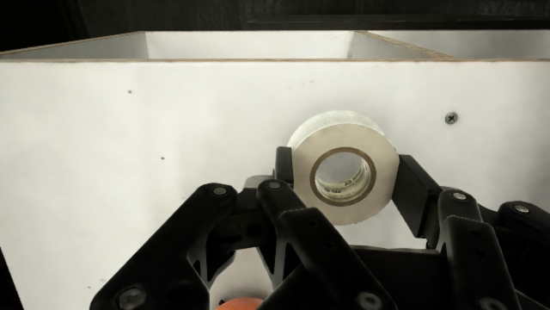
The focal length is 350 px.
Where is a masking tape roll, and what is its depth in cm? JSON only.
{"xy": [320, 194], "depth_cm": 16.5}
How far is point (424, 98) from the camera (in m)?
0.202
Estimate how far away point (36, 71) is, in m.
0.202
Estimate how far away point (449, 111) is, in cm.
20.4
